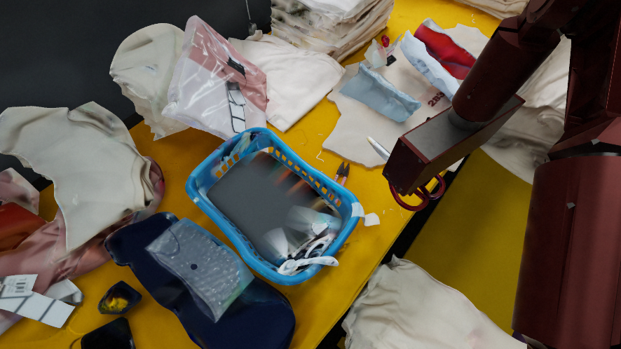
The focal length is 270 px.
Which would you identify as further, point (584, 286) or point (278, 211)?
point (278, 211)

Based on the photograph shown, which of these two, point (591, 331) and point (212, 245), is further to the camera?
point (212, 245)

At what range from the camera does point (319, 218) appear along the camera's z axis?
1.682ft

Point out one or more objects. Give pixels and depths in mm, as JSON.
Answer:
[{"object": "bubble wrap bag", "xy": [218, 275], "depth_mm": 432}, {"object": "blue plastic basket", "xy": [266, 139], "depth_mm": 567}, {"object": "cream clothes", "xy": [102, 160], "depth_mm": 497}, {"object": "clear bag", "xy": [216, 98], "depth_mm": 553}, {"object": "navy garment", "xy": [238, 344], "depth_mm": 397}]

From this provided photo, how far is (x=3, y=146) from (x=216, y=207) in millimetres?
416

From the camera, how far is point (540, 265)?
0.16 m

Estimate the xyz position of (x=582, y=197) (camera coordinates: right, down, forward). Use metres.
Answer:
(0.144, 0.013, 0.154)

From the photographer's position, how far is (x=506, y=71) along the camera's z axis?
24.6 centimetres

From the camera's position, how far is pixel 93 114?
545 mm

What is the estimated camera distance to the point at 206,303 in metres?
0.42

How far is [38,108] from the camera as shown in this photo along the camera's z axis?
0.50m

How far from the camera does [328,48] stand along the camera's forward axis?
774mm

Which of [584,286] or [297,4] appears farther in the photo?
[297,4]

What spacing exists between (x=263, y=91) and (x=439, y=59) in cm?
47.4

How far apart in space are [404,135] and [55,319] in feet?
2.09

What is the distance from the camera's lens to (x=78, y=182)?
48.8cm

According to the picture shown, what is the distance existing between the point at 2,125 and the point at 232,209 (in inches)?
18.01

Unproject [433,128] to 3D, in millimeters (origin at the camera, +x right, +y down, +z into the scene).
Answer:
(138, -52, 321)
